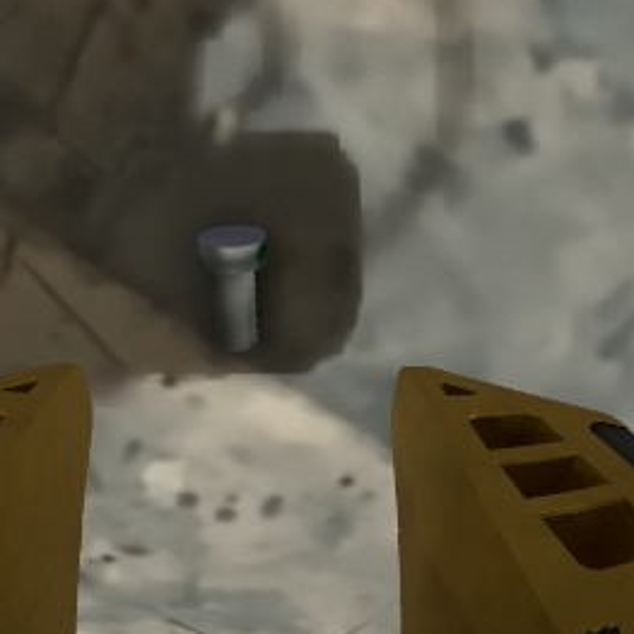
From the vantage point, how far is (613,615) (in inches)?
1.48

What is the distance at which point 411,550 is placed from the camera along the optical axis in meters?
0.083

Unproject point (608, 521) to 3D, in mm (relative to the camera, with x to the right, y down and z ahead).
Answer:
(32, 24, 56)

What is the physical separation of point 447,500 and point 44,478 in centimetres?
5.2

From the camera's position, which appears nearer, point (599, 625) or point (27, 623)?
point (599, 625)

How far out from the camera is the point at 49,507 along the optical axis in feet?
0.233

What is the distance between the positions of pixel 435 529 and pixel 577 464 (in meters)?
0.020

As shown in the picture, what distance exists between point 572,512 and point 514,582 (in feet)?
0.037

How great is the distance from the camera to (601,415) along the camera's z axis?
0.236ft

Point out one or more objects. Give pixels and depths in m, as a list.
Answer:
- grey bolt (239,256): 0.137 m

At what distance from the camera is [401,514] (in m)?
0.091

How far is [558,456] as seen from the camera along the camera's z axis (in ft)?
0.208

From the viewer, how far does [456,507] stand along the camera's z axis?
6.3cm

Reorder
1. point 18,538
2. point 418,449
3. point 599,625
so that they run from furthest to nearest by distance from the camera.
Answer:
point 418,449, point 18,538, point 599,625

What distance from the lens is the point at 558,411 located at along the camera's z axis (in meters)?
0.075

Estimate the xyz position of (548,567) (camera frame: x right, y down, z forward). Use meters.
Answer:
(0.020, 0.022, 0.044)

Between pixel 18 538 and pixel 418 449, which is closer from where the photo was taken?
pixel 18 538
